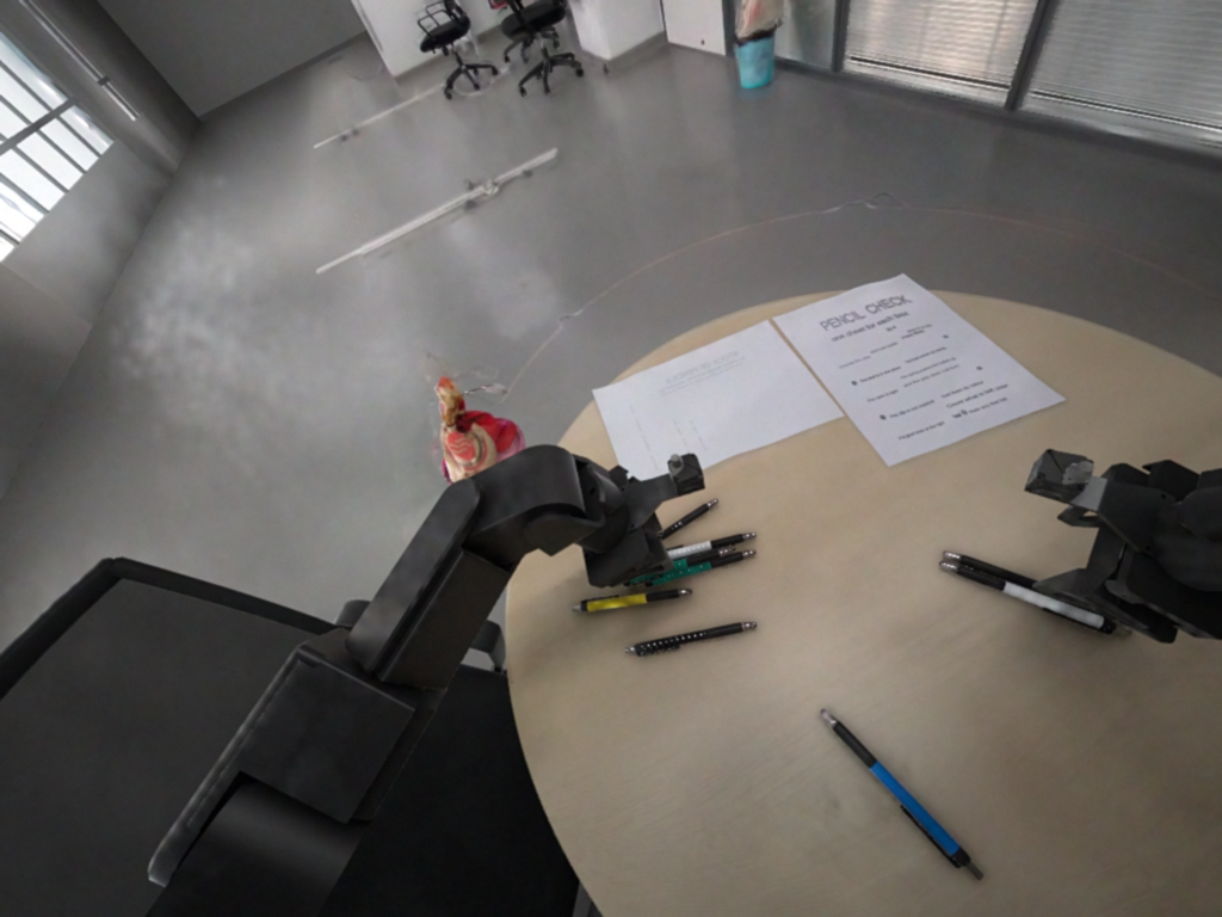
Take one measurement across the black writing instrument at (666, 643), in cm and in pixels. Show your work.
Physical size ~ 12.9 cm
Edges: (625, 652), (742, 628)
Apparent size = sqrt((742 - 625)**2 + (652 - 628)**2) = 119 px
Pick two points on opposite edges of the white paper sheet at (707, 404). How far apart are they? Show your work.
Physical size ~ 30.0 cm
Edges: (611, 441), (805, 367)
Apparent size = sqrt((805 - 611)**2 + (441 - 367)**2) = 208 px
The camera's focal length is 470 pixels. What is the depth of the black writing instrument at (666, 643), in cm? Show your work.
Distance from the camera = focal length * physical size / apparent size = 470 * 12.9 / 119 = 50.9 cm
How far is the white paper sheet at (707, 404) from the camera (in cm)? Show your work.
Distance from the camera = focal length * physical size / apparent size = 470 * 30.0 / 208 = 67.8 cm
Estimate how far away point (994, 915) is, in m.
0.345
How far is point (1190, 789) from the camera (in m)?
0.352
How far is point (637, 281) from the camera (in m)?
2.157
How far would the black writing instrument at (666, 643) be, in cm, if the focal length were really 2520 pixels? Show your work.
Distance from the camera = focal length * physical size / apparent size = 2520 * 12.9 / 119 = 273.2 cm
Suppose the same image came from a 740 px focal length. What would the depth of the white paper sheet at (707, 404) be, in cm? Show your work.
Distance from the camera = focal length * physical size / apparent size = 740 * 30.0 / 208 = 106.7 cm
